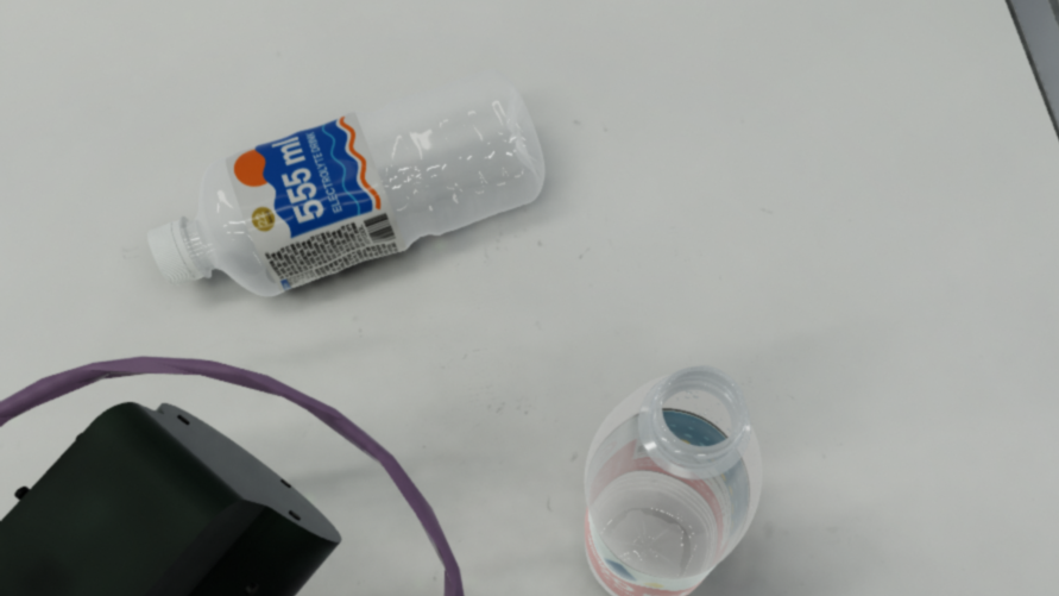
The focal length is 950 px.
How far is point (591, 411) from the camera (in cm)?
49.9
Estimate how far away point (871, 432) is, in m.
0.499
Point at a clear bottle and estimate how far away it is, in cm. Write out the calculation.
Position in the image: (485, 149)
Edges: (178, 250), (533, 126)
Size in the image = √((533 − 178)² + (250 − 126)²) = 376 px
Actual size ≈ 18.6 cm
Depth = focal length × actual size ÷ size in the image = 950 × 18.6 ÷ 376 = 47.0 cm
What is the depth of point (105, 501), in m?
0.203
